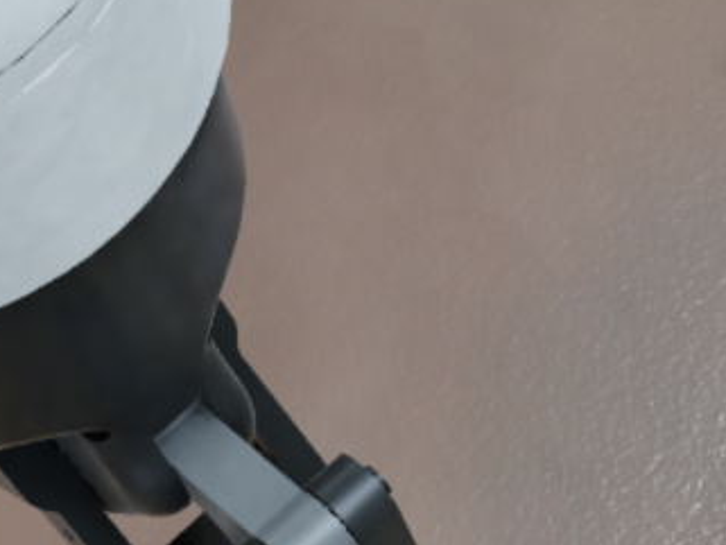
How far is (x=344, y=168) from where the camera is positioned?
0.951m

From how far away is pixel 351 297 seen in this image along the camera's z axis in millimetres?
939

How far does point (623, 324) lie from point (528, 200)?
0.112ft

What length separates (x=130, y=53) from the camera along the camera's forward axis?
1.744ft

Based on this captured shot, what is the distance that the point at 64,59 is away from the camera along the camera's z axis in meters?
0.520

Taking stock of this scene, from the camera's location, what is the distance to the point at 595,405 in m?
0.931

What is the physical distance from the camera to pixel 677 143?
3.142 feet

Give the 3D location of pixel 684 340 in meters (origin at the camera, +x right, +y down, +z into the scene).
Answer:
(0.067, 0.014, 0.938)

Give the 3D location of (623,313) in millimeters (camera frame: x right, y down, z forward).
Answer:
(54, 8, 940)

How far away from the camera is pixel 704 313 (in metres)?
0.941

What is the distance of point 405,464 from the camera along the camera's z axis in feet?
3.030

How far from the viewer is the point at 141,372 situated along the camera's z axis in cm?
59.2

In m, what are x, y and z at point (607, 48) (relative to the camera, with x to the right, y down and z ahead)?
(0.052, -0.048, 0.966)
